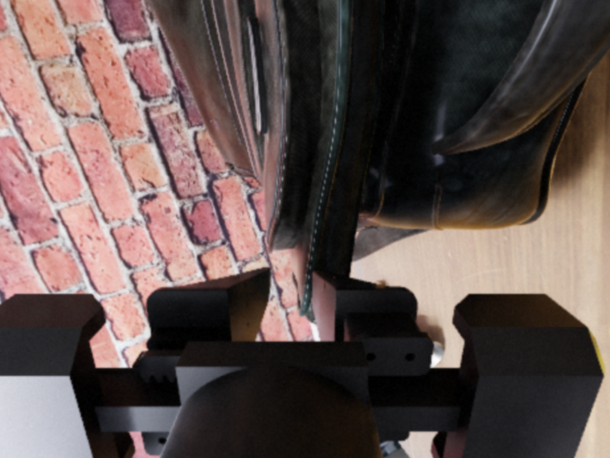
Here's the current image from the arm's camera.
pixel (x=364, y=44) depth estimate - 13 centimetres.
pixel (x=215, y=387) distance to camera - 8 centimetres.
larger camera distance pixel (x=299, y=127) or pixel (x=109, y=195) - Pixel (x=109, y=195).
